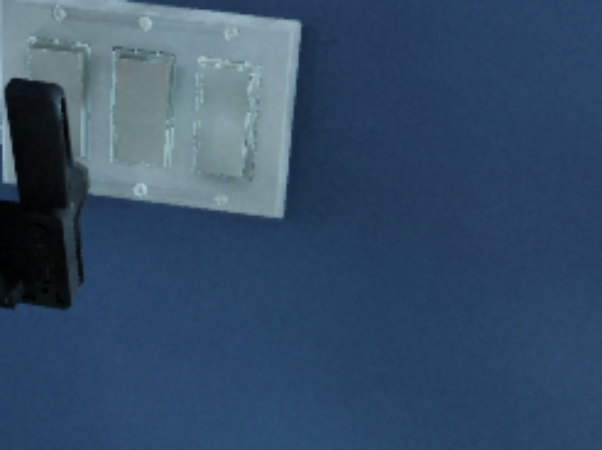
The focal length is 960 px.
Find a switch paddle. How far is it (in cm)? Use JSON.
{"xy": [221, 94], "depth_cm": 51.1}
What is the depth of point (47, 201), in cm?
37.9
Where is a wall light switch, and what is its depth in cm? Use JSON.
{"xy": [265, 125], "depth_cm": 51.8}
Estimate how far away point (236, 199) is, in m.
0.537
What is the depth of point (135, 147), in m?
0.529
